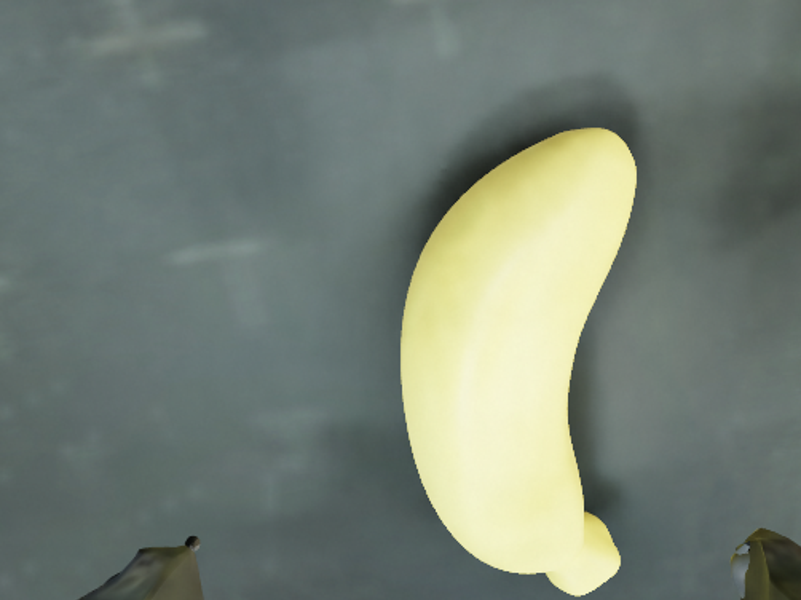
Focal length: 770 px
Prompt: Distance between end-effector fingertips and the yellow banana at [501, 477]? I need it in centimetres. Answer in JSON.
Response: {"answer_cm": 2.2}

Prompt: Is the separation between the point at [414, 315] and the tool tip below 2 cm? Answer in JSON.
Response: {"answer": false}

